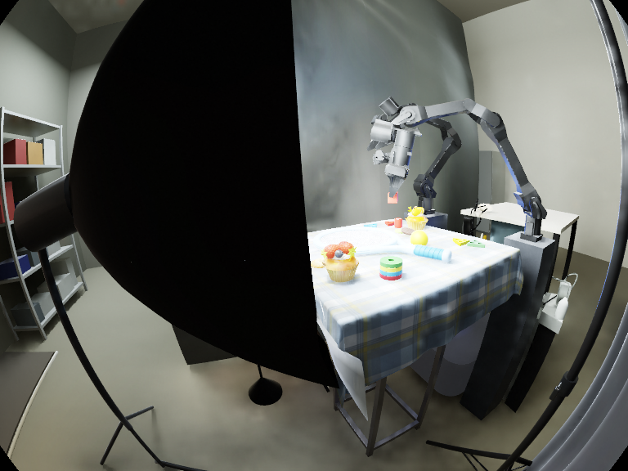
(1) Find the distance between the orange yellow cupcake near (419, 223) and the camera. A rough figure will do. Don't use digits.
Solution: seventy-six centimetres
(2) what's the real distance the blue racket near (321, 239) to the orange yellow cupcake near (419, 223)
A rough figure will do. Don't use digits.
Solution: thirty-one centimetres
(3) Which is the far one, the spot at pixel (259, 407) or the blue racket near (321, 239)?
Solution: the spot at pixel (259, 407)
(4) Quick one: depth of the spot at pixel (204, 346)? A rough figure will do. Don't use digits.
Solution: one hundred twenty-one centimetres
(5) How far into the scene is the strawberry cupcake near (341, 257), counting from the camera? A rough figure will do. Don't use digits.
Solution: forty-five centimetres
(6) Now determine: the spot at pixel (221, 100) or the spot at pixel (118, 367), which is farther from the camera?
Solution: the spot at pixel (118, 367)
